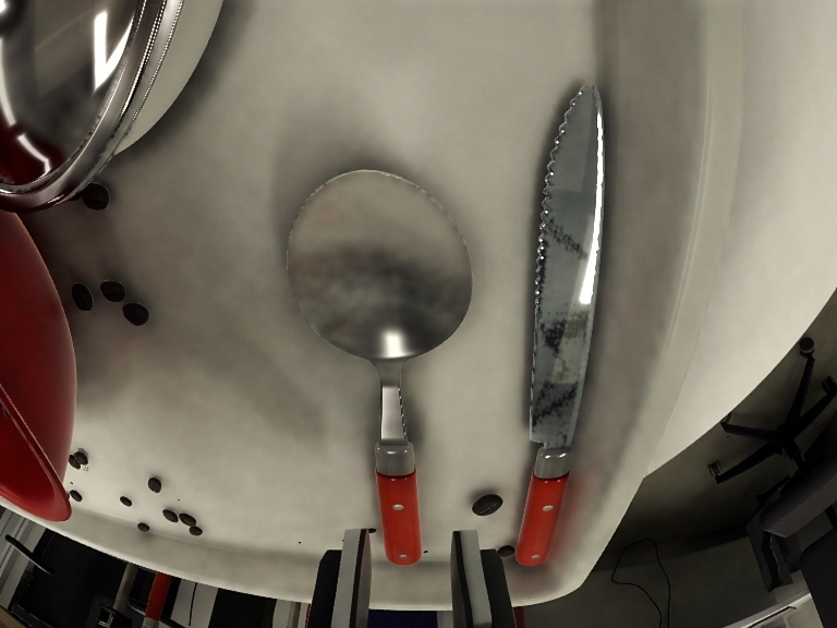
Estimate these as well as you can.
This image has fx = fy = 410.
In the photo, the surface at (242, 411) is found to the left of the gripper.
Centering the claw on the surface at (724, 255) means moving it 9.5 cm to the right and 9.0 cm up.
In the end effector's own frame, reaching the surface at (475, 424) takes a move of 2.1 cm to the right, 2.9 cm up and 2.9 cm forward.
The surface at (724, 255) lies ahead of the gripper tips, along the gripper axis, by 1.2 cm.
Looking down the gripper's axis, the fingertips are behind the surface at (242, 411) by 3.1 cm.
